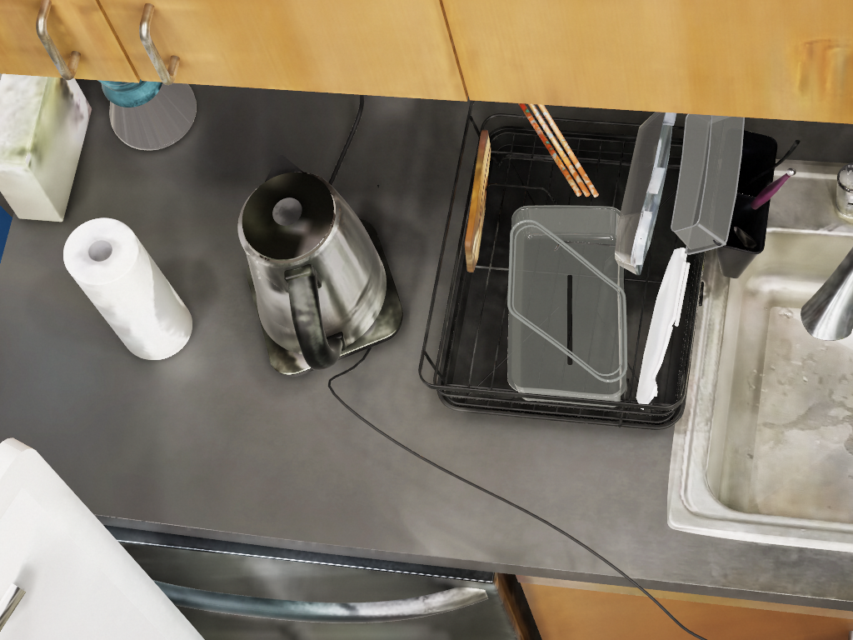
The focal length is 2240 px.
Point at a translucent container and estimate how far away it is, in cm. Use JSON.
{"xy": [655, 139], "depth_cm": 257.8}
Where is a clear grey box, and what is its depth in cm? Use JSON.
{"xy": [708, 134], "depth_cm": 255.9}
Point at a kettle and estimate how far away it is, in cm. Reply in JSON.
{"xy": [296, 269], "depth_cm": 253.5}
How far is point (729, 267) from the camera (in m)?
2.603
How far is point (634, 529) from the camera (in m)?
2.571
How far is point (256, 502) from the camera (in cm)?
266.1
